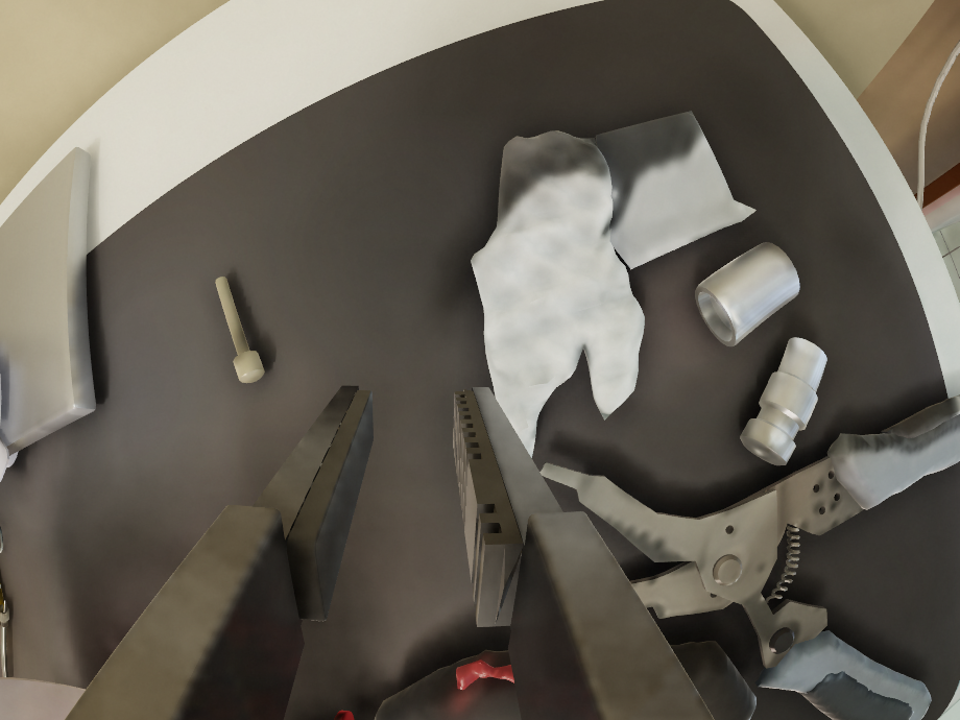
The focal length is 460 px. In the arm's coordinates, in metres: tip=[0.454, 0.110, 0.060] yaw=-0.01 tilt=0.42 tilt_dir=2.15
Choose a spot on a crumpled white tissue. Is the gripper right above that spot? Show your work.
Crumpled white tissue: at (561, 236)
Where the gripper would land: (448, 415)
Gap right in the image ≈ 0.034 m
Gap up in the image ≈ 0.048 m
Image right, in the arm's axes = (cos(yaw), sin(yaw)) = (cos(-0.01), sin(-0.01)) = (1.000, -0.010)
Image up, in the arm's axes = (-sin(yaw), cos(yaw)) = (0.010, 1.000)
Move = gap right * image right + gap up * image up = 0.034 * (1.000, -0.010) + 0.048 * (0.010, 1.000) = (0.034, 0.048) m
New position = tip + move = (0.454, 0.110) + (0.034, 0.048) = (0.488, 0.158) m
Distance to move = sqrt(0.034^2 + 0.048^2) = 0.059 m
Lined up (within 0.02 m)? 0.059 >= 0.02, so no
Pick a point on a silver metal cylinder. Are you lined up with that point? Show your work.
Silver metal cylinder: at (742, 298)
Where the gripper would land: (448, 415)
Gap right in the image ≈ 0.082 m
Gap up in the image ≈ 0.029 m
Image right, in the arm's axes = (cos(yaw), sin(yaw)) = (cos(-0.01), sin(-0.01)) = (1.000, -0.010)
Image up, in the arm's axes = (-sin(yaw), cos(yaw)) = (0.010, 1.000)
Move = gap right * image right + gap up * image up = 0.082 * (1.000, -0.010) + 0.029 * (0.010, 1.000) = (0.082, 0.028) m
New position = tip + move = (0.454, 0.110) + (0.082, 0.028) = (0.536, 0.138) m
Distance to move = sqrt(0.082^2 + 0.028^2) = 0.087 m
Lined up (within 0.02 m)? 0.087 >= 0.02, so no
